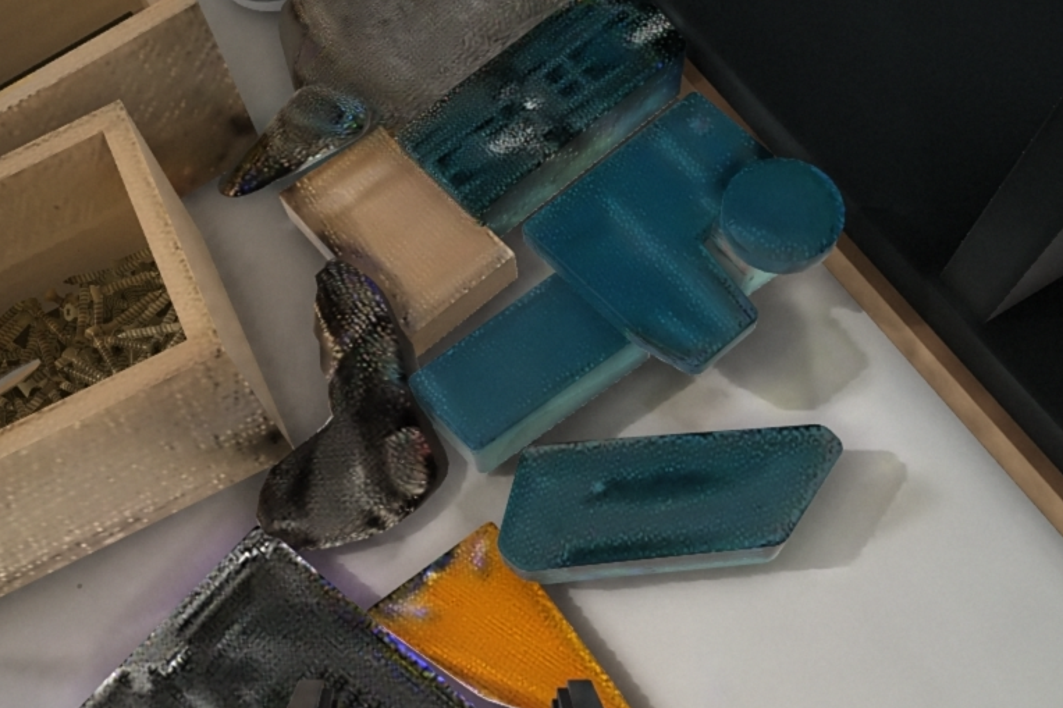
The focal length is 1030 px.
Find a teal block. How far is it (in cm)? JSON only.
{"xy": [707, 509], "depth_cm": 31.7}
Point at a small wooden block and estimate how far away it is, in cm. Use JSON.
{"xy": [388, 219], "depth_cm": 38.0}
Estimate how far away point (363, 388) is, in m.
0.347
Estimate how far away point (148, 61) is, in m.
0.354
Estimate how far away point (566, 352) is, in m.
0.340
